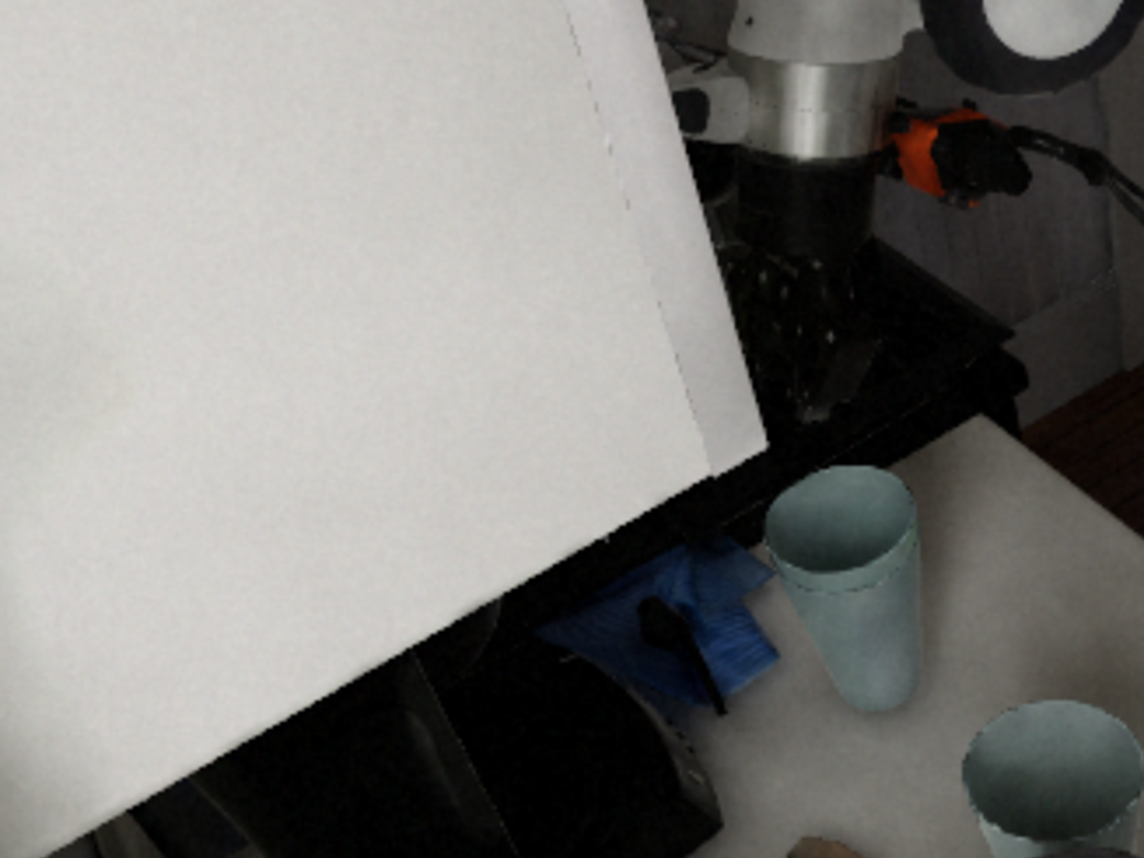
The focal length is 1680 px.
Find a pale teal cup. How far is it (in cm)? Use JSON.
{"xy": [865, 520], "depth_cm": 101.0}
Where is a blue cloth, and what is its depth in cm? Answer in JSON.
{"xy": [589, 625], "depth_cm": 113.4}
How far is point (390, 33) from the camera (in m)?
0.395
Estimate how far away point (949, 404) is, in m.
1.226
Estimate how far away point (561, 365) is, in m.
0.472
